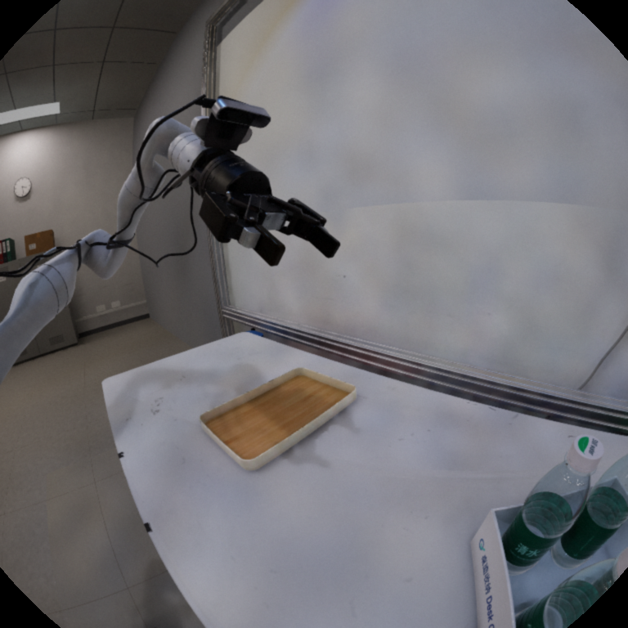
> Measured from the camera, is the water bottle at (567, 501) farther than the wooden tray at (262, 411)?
no
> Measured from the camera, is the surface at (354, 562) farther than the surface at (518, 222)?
no
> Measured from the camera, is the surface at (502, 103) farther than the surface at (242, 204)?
yes
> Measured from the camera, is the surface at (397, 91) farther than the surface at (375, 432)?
yes
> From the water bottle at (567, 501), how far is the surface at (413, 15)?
111.6 cm
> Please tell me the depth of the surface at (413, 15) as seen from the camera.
45.2 cm
